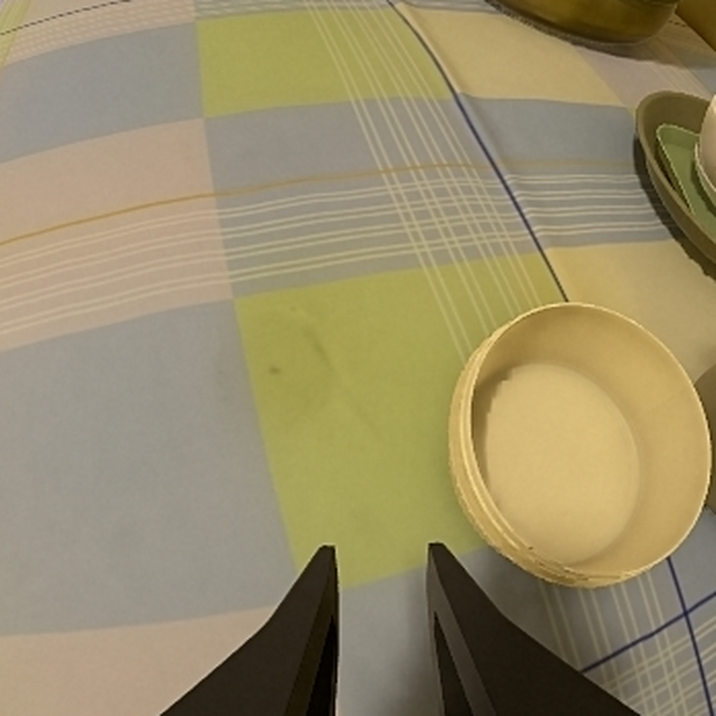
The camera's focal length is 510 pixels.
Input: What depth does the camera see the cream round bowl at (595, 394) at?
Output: 243 mm
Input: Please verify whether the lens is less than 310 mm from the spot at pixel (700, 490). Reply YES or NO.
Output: YES
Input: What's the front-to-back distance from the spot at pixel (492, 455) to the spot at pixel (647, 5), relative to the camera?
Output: 119 mm
